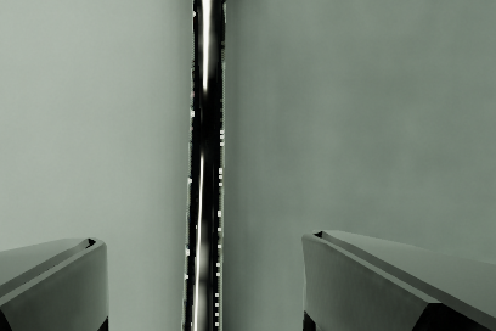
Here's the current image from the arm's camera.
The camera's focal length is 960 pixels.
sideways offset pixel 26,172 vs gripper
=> 3.5 cm left, roughly.
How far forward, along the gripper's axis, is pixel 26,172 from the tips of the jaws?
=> Something like 6.3 cm.
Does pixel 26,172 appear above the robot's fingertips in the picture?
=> Yes.
